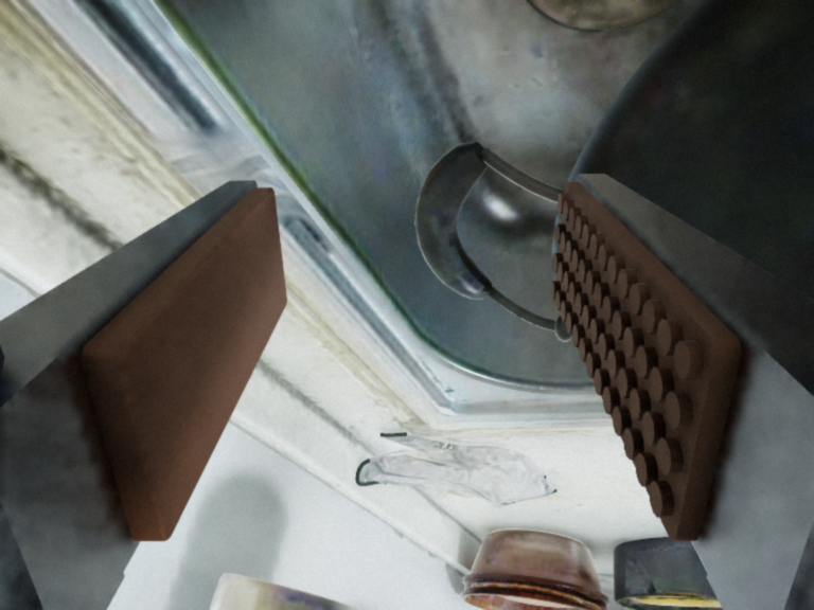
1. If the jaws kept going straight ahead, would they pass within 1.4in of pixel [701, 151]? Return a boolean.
False
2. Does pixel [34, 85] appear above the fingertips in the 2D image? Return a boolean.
True
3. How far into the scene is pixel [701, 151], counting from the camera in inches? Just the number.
6.7
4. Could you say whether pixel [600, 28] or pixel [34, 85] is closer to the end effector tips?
pixel [34, 85]
